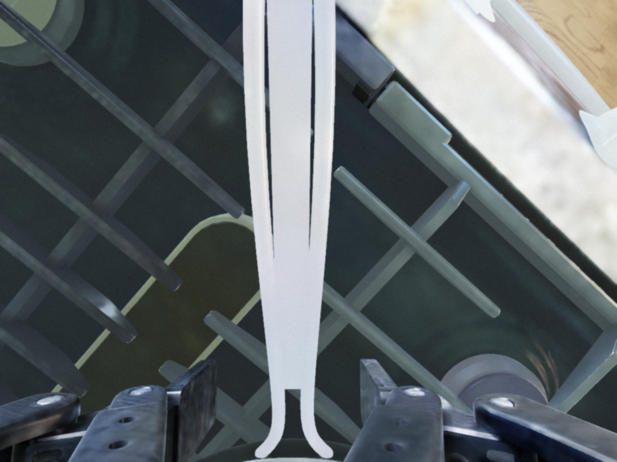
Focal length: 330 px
Q: dist the stove grate located at (468, 182) to the frying pan located at (289, 352)?
A: 5.8in
Q: how far away is the surface at (521, 461) from the camera in this shot
A: 2.7in
Q: I want to know how far the stove grate located at (468, 182) is from the camera.
A: 7.8in
Q: what depth is the surface at (305, 243) at
A: 4.4in
Q: Which is further into the scene, the frying pan located at (289, 352) or the surface at (494, 163)?
A: The surface at (494, 163)
Q: For this image, determine the depth of the surface at (444, 55).
A: 7.7in
Q: I'd like the distance from the camera to the surface at (44, 171).
A: 7.3in
Q: Along the viewing direction, how far away is the surface at (184, 281)?
A: 8.7in
